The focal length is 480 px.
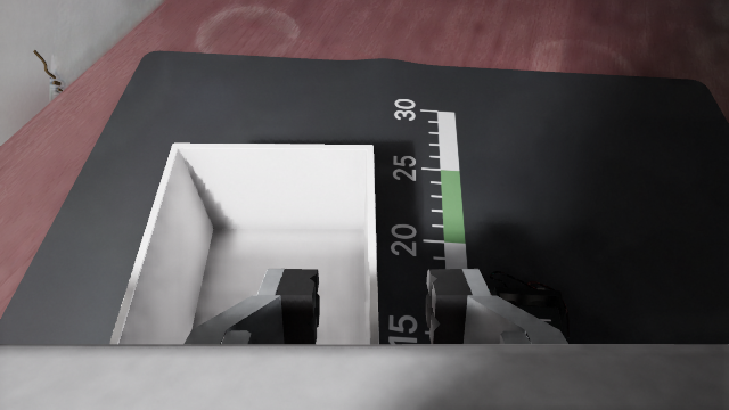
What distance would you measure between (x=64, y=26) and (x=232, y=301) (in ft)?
0.82

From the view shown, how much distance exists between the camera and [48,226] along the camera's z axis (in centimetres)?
25.3

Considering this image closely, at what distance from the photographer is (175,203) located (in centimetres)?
19.8

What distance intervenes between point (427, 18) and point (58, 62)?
27.2cm

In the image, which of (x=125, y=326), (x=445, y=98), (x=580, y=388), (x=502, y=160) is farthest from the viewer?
(x=445, y=98)

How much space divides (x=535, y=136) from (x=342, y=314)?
169mm

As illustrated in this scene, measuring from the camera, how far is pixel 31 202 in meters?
0.26

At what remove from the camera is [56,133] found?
0.961ft

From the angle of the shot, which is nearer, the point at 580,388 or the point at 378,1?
the point at 580,388

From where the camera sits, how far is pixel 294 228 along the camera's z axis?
0.25m

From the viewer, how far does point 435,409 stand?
7.5 cm

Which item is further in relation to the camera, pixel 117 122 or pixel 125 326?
pixel 117 122

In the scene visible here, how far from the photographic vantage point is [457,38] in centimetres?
36.2

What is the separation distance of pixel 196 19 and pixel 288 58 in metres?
0.09

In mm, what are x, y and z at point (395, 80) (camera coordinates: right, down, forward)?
(21, -85, 325)

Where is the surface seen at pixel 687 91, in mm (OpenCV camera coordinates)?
(221, -78, 327)

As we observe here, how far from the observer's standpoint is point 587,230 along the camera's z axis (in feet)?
0.84
